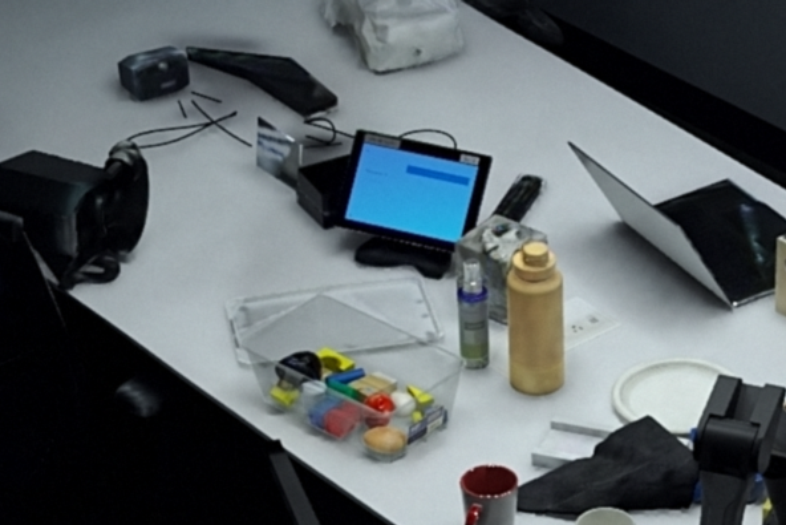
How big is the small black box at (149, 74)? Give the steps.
Actual size ≈ 13.6 cm
Edges: (120, 82), (188, 65)
Apparent size = sqrt((188 - 120)^2 + (82 - 65)^2) = 70 px
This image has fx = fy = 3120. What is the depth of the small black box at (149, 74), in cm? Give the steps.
Depth = focal length * actual size / apparent size = 3120 * 13.6 / 70 = 606.2 cm
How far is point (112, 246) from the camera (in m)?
5.414
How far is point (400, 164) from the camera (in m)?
5.357
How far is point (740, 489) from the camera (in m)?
4.025
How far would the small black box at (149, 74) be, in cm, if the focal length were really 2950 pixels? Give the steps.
Depth = focal length * actual size / apparent size = 2950 * 13.6 / 70 = 573.1 cm
